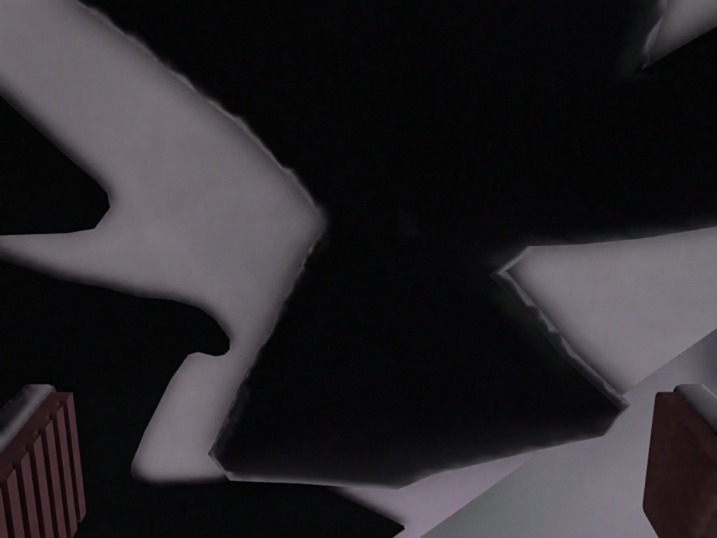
How far is the spot at pixel <288, 414> from the spot at pixel <387, 132>, in centimeters? A rough figure will do. Say it as you would aloud. -> Six centimetres
Estimate the distance that separates the spot at pixel <377, 181> and the spot at pixel <356, 445>. In centimeters, please. A rough figure will do. Say it as you would aloud. -> Six centimetres
Guess how far the spot at pixel <455, 204> is from the lens. In centimeters, please. A rough figure will do. Say it as you would aloud. -> Twelve centimetres
Which is the more distant of the spot at pixel <657, 417> and the spot at pixel <192, 368>? -> The spot at pixel <192, 368>
Which sits further from the lens, the spot at pixel <377, 181> or the spot at pixel <288, 414>? -> The spot at pixel <288, 414>
What is the depth value of the spot at pixel <356, 445>, in centimeters? A rough figure will do. Say it as you would aloud. -> Sixteen centimetres
At what distance from the camera does the spot at pixel <387, 132> appear, in centimeters? A rough figure will do. Say it as you would aloud. -> Eleven centimetres
